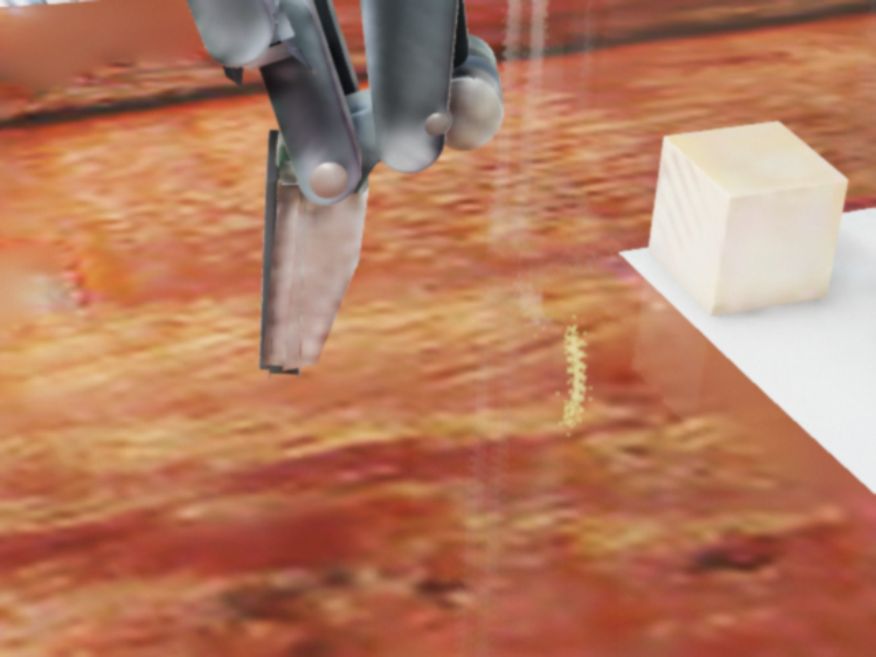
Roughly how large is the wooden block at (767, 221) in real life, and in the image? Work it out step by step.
True size ≈ 4.1 cm
Edge pixels: (654, 206), (838, 231)
Apparent size = √((838 − 654)² + (231 − 206)²) = 186 px
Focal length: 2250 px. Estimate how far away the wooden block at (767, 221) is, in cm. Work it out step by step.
Distance from the camera = focal length × true size / apparent size = 2250 × 4.1 / 186 = 49.6 cm
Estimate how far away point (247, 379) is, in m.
0.455
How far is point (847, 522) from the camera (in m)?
0.428
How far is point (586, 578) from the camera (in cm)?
40.7
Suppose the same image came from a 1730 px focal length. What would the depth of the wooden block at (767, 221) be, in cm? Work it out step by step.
Distance from the camera = focal length × true size / apparent size = 1730 × 4.1 / 186 = 38.1 cm
